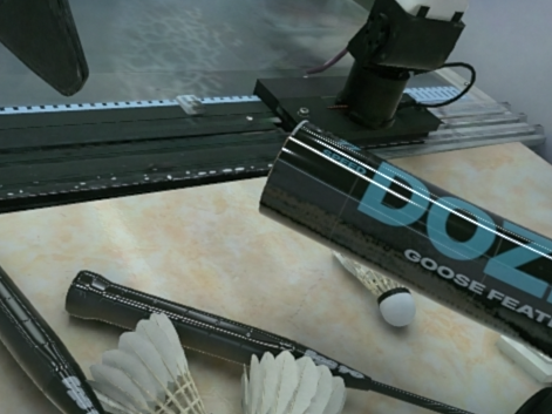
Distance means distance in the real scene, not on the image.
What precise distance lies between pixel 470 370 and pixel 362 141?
30.0 cm

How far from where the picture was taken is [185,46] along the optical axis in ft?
2.676

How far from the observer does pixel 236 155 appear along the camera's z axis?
638 millimetres

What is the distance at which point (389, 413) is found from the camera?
0.446 meters

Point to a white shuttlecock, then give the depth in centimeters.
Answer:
(156, 341), 36.9 centimeters

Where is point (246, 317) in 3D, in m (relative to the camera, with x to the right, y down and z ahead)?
(-0.022, 0.080, 0.478)

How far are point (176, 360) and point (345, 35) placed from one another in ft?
2.407

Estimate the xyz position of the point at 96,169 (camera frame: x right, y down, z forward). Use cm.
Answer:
(-15.6, -3.3, 55.8)

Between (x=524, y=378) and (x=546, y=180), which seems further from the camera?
(x=546, y=180)

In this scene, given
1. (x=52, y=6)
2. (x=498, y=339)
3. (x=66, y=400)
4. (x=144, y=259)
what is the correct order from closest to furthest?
(x=52, y=6) → (x=66, y=400) → (x=144, y=259) → (x=498, y=339)

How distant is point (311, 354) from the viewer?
42.0 cm

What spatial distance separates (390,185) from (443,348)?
187 mm

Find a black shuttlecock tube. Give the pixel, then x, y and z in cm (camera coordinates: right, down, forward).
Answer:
(502, 294), at (12.4, 4.8, 36.6)

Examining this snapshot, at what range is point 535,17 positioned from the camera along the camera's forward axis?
2.928 feet

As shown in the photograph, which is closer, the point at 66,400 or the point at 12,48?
the point at 12,48

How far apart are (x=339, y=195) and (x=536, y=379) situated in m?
0.250

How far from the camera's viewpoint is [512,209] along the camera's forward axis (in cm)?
71.5

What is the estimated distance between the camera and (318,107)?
2.351 feet

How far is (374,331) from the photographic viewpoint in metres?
0.505

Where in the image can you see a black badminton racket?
(206, 332)
